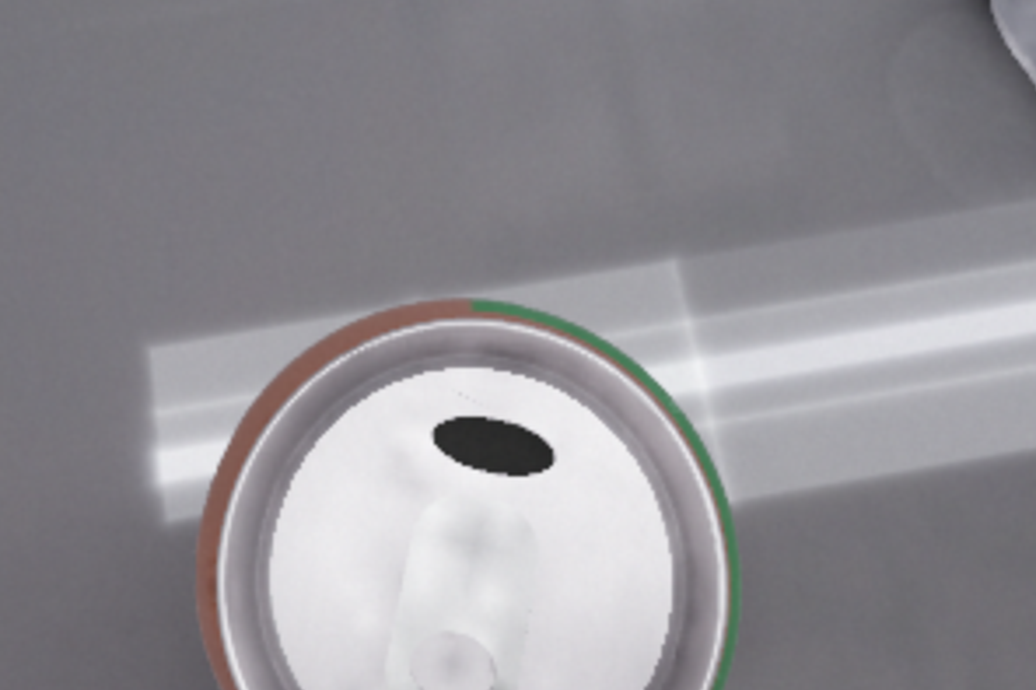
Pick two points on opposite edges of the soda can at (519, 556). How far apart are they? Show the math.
Physical size ≈ 6.2 cm
Endpoints: (196, 556), (742, 556)
Size in pixels = 742 - 196 = 546 px
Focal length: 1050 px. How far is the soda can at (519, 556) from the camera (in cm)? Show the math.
Distance = focal length × physical size / size in pixels = 1050 × 6.2 / 546 = 11.9 cm
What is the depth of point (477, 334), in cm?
11.9
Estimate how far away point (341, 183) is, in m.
0.251
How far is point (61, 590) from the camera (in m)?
0.227
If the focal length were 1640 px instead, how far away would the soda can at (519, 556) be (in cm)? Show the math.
Distance = focal length × physical size / size in pixels = 1640 × 6.2 / 546 = 18.6 cm
